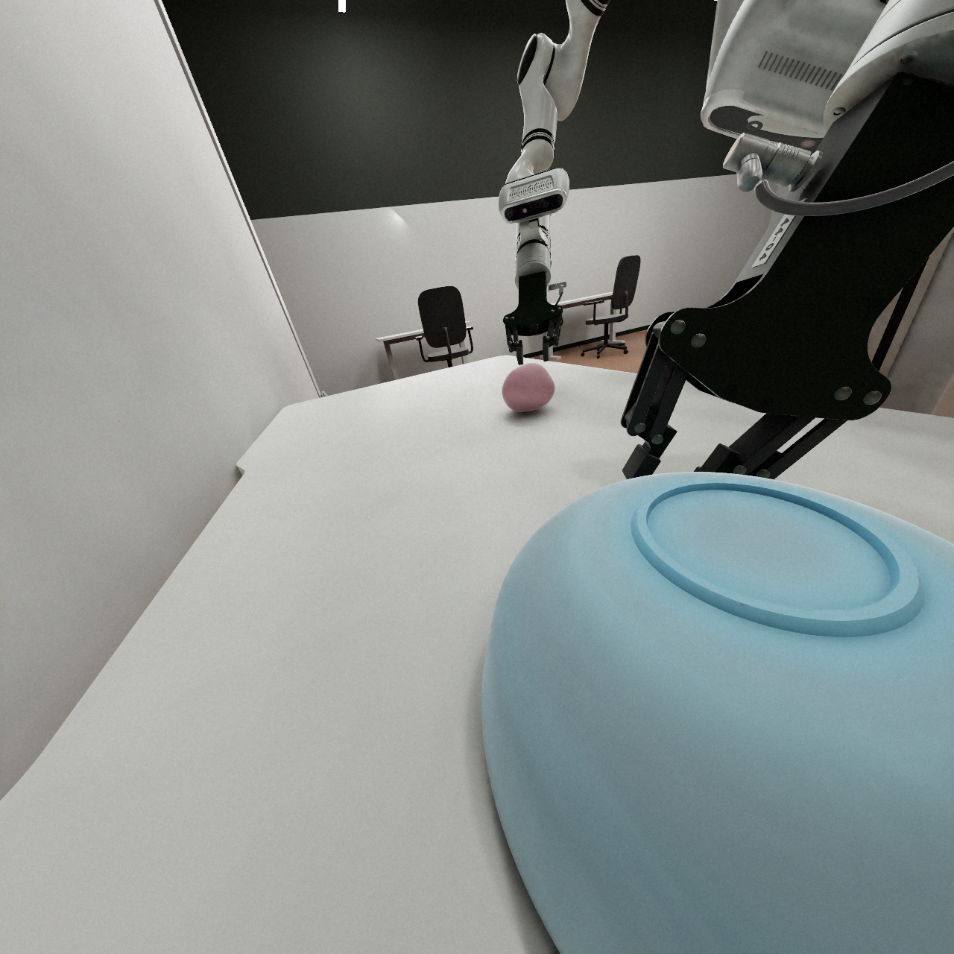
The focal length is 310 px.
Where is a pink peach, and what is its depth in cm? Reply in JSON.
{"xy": [517, 395], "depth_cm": 37.8}
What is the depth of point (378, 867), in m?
0.087
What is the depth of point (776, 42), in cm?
14.2
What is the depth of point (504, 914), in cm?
7.7
